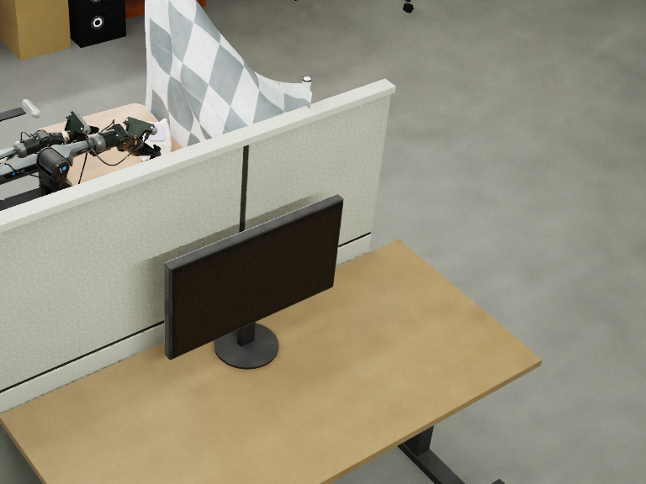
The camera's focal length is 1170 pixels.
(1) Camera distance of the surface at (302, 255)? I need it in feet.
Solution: 11.4 feet
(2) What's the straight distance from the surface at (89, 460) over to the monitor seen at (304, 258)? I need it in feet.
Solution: 2.8 feet
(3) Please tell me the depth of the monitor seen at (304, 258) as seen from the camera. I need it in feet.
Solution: 11.4 feet
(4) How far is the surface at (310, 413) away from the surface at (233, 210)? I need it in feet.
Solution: 2.1 feet
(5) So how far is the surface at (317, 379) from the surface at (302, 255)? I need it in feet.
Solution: 1.3 feet
